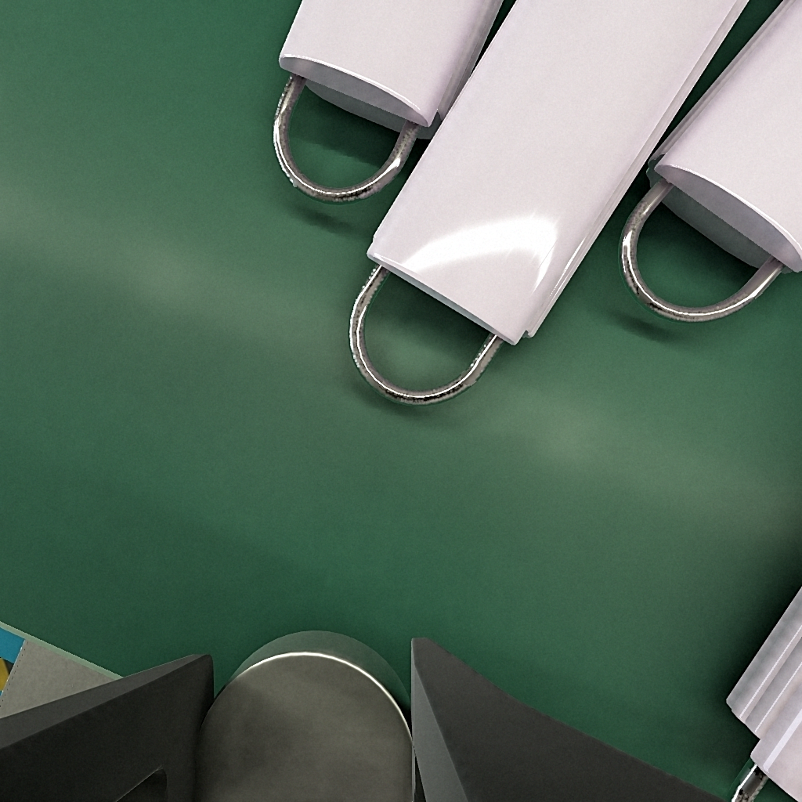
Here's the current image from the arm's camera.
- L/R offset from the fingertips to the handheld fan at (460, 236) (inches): right 0.9
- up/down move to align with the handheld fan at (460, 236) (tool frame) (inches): up 2.8
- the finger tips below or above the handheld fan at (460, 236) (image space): below
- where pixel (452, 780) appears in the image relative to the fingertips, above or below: below
